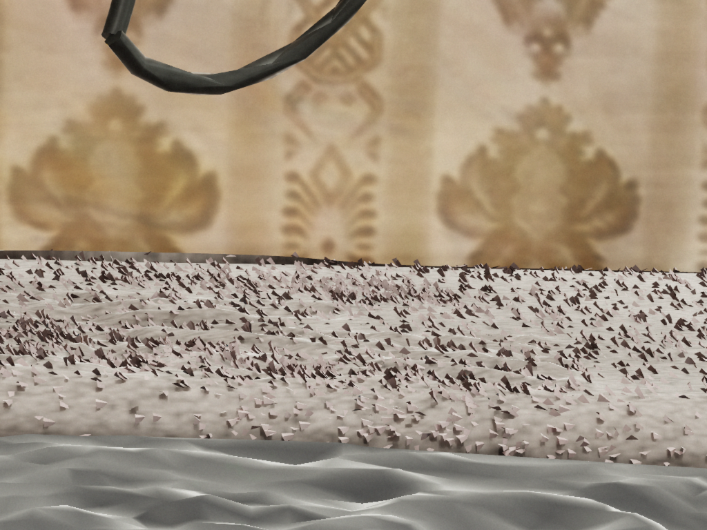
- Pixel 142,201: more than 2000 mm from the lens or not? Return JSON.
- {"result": false}
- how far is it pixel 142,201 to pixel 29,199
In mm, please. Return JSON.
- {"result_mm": 37}
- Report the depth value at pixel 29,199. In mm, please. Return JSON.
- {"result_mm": 868}
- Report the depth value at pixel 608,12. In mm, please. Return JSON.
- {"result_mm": 891}
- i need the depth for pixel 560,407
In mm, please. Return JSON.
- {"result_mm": 478}
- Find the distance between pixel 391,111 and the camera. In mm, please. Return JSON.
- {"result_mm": 883}
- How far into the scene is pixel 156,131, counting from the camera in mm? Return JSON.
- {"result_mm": 872}
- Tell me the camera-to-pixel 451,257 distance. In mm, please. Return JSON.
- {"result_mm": 892}
